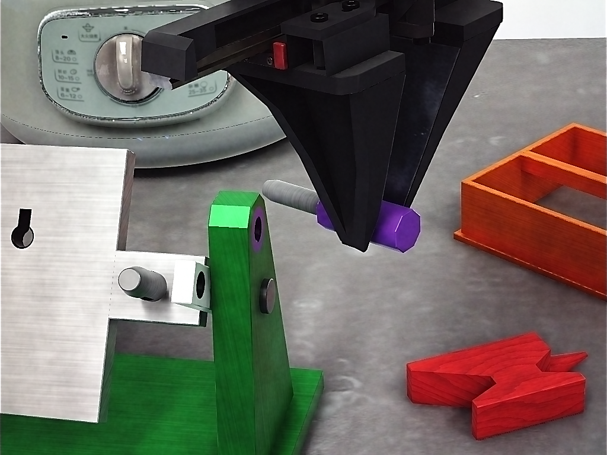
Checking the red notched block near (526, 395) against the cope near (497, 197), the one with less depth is the red notched block.
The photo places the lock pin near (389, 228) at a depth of 40.2 cm.
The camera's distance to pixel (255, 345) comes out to 48.0 cm.
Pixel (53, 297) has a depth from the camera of 50.3 cm.
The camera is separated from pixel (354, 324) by 61.7 cm.
